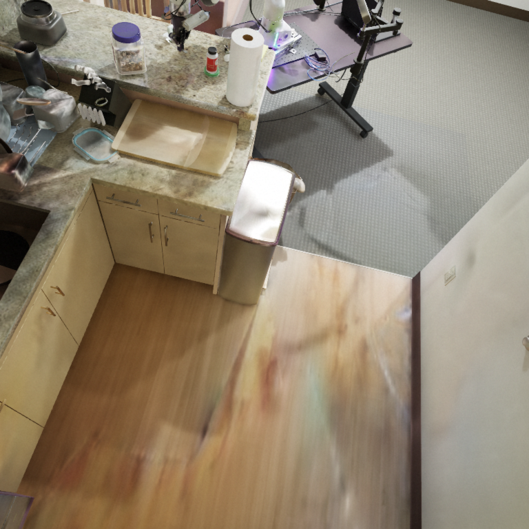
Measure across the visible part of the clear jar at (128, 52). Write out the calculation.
Actual span ≈ 12.8 cm
Edge pixels: (113, 54), (144, 51)
Apparent span = √((144 - 113)² + (54 - 51)²) = 31 px
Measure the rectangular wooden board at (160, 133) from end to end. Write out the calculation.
Actual span ≈ 49.6 cm
Edge pixels: (121, 124), (233, 151)
Apparent span = √((233 - 121)² + (151 - 124)²) = 115 px
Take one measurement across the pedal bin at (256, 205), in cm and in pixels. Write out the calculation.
Actual span ≈ 79.9 cm
Edge pixels: (234, 301), (271, 163)
Apparent span = √((271 - 234)² + (301 - 163)²) = 143 px
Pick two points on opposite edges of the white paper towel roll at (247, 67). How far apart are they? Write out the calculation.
Actual span ≈ 12.8 cm
Edge pixels: (228, 64), (259, 69)
Apparent span = √((259 - 228)² + (69 - 64)²) = 31 px
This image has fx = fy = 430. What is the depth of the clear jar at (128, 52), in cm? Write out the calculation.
Depth = focal length · actual span / apparent span = 430 · 12.8 / 31 = 177.5 cm
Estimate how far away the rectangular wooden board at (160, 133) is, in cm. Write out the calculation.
Depth = focal length · actual span / apparent span = 430 · 49.6 / 115 = 185.5 cm
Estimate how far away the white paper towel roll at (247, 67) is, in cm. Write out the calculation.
Depth = focal length · actual span / apparent span = 430 · 12.8 / 31 = 177.5 cm
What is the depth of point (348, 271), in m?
2.72
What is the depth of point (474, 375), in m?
1.85
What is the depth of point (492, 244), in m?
1.95
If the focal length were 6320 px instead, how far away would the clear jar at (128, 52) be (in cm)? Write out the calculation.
Depth = focal length · actual span / apparent span = 6320 · 12.8 / 31 = 2609.5 cm
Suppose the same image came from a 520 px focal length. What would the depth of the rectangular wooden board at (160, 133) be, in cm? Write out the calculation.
Depth = focal length · actual span / apparent span = 520 · 49.6 / 115 = 224.3 cm
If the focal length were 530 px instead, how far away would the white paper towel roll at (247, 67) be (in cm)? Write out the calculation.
Depth = focal length · actual span / apparent span = 530 · 12.8 / 31 = 218.8 cm
